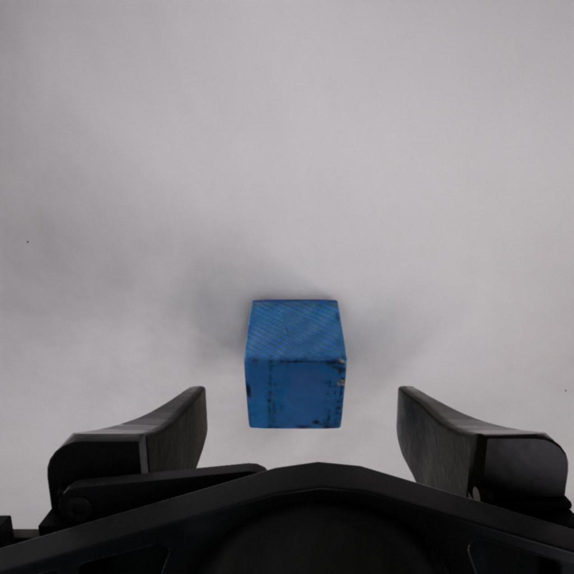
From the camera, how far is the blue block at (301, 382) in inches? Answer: 8.3 in
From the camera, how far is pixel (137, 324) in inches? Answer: 10.1 in
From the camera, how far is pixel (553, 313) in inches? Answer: 9.8 in
